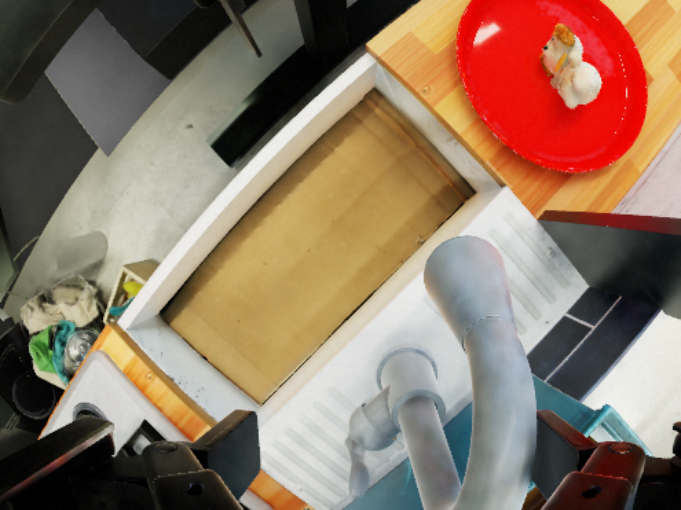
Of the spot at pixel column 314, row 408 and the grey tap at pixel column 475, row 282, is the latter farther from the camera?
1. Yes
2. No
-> 2.
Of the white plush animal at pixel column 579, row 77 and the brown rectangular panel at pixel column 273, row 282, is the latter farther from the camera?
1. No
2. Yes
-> 2.
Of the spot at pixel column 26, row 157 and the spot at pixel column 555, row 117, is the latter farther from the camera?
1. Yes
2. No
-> 2.
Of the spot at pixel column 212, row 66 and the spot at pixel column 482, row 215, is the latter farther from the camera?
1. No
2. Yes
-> 1.
